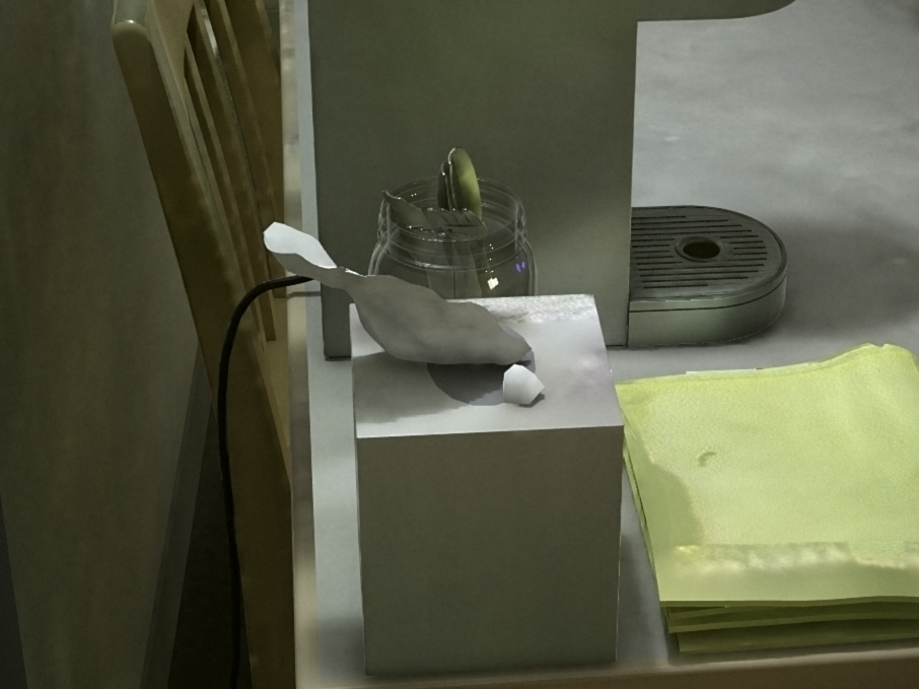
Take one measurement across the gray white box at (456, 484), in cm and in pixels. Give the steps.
Real size ≈ 11.3 cm
Edges: (356, 489), (622, 478)
Apparent size = √((622 - 356)² + (489 - 478)²) = 266 px
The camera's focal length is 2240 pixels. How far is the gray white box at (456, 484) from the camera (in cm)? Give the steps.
Distance from the camera = focal length · real size / apparent size = 2240 · 11.3 / 266 = 95.2 cm
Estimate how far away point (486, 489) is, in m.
0.948
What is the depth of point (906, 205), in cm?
138.0
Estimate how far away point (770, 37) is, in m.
1.599
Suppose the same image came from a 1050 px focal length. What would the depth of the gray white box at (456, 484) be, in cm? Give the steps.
Distance from the camera = focal length · real size / apparent size = 1050 · 11.3 / 266 = 44.6 cm
